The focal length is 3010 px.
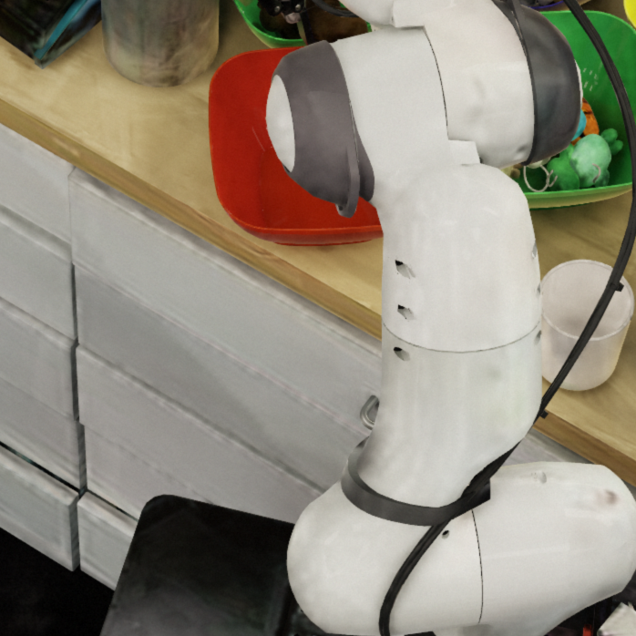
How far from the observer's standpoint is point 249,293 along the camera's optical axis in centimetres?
267.9

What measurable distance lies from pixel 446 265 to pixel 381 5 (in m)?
0.193

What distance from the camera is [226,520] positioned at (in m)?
2.598

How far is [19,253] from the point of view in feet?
9.477

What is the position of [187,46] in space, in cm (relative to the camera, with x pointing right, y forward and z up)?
(-11.6, 267.5, 24.1)

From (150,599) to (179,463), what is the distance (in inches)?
18.14

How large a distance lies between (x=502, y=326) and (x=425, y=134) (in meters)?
0.139

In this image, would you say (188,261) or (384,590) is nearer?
(384,590)

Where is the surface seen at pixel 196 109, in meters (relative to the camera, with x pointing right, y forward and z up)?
(-0.109, 2.702, 0.187)

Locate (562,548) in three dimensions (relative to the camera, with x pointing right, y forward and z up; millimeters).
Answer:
(172, 2118, -162)

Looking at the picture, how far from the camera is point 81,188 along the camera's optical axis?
271.7 cm

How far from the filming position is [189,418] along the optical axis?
114.99 inches

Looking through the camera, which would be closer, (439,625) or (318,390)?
(439,625)

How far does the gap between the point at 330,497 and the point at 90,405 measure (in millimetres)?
930

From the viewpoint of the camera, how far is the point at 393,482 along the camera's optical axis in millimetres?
2085

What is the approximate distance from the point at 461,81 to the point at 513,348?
0.602 ft

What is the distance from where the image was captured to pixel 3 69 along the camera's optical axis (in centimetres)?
271.9

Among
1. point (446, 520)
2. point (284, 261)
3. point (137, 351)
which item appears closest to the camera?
point (446, 520)

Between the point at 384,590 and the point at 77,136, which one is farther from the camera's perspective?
the point at 77,136

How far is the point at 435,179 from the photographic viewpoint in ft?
6.599

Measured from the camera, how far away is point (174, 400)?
115.23 inches

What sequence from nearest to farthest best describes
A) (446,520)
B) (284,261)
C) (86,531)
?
(446,520), (284,261), (86,531)

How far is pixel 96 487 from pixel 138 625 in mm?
651
